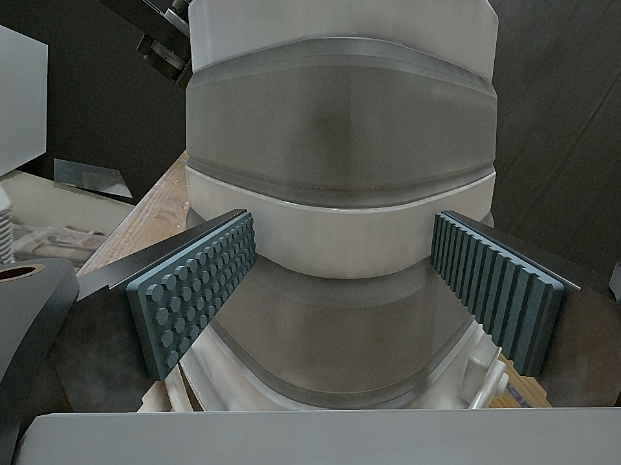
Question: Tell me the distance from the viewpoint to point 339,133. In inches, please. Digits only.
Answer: 3.1

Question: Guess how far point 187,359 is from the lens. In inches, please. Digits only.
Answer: 7.1

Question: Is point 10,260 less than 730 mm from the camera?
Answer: nope

